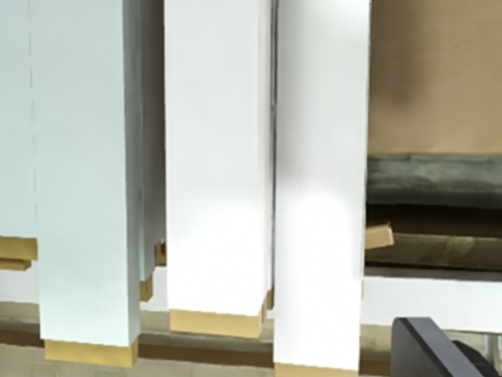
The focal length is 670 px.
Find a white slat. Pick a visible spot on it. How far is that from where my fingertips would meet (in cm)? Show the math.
Where the fingertips would meet: at (189, 351), depth ≈ 14.7 cm
White slat: at (302, 334), depth ≈ 17.9 cm
Ahead = object depth − fingertip depth = 17.9 − 14.7 = 3.2 cm
Right of the fingertips ≈ 2.9 cm
Down from the fingertips ≈ 0.6 cm
Total distance = √(ahead² + right² + down²) = √(3.2² + 2.9² + 0.6²) = 4.4 cm
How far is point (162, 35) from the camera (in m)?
0.19
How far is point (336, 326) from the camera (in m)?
0.18
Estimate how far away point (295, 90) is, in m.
0.17
